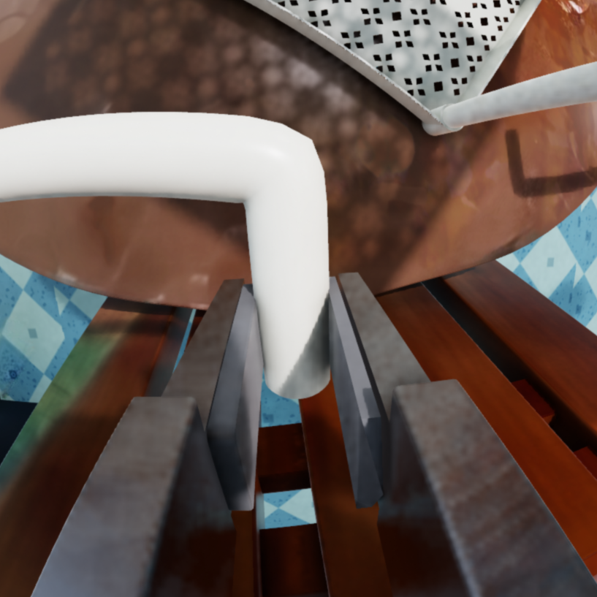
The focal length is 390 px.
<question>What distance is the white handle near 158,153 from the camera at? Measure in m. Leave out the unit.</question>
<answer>0.053</answer>
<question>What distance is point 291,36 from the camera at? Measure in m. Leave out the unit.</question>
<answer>0.227</answer>
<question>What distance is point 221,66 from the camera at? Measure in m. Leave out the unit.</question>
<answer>0.229</answer>
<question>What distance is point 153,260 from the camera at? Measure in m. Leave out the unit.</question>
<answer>0.265</answer>
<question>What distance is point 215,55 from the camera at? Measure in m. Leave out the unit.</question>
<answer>0.227</answer>
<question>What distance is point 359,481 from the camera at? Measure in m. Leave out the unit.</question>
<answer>0.041</answer>
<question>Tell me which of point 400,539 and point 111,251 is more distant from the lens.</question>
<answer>point 111,251</answer>
